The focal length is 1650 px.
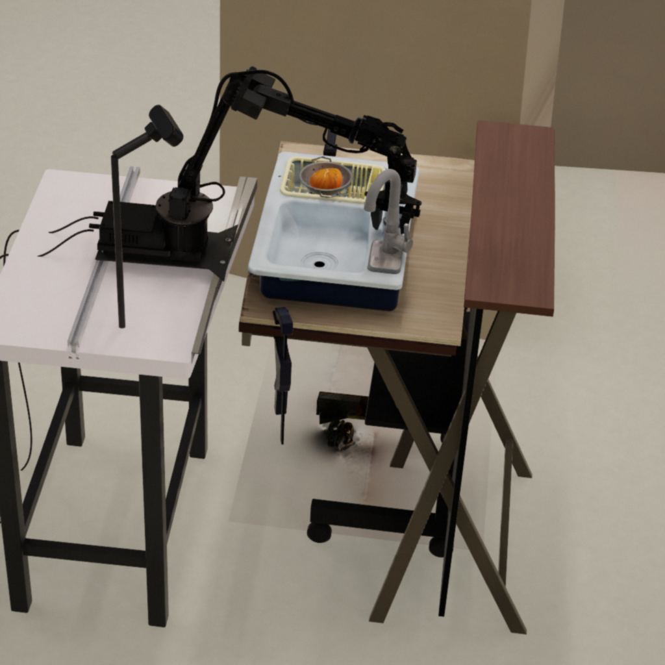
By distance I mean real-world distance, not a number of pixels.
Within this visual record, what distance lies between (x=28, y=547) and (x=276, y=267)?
0.808 m

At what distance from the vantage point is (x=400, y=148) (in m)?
2.822

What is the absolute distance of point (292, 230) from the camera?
3.048m

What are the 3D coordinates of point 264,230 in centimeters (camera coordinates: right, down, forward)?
(-12.1, -18.3, 294.4)

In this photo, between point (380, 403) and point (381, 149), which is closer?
point (381, 149)

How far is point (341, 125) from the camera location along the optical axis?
282.2cm

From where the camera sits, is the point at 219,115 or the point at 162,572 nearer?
the point at 219,115

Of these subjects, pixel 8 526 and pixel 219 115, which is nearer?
pixel 219 115

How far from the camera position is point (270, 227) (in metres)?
2.952

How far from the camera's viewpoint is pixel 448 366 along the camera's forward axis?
133.77 inches

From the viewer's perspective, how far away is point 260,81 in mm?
2843

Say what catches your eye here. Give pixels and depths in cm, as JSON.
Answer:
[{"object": "metal strainer", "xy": [304, 171], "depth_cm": 308.8}, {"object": "toy sink", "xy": [298, 267], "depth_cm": 286.1}, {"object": "yellow dish rack", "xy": [374, 169], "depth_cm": 311.3}]

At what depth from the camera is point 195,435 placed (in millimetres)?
3651

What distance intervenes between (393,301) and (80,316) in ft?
1.819

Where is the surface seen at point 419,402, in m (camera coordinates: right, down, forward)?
(0.175, 0.141, 3.304)

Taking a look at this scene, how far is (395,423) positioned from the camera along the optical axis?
3254 millimetres

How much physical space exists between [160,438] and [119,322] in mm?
233

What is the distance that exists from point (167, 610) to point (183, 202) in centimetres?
87.3
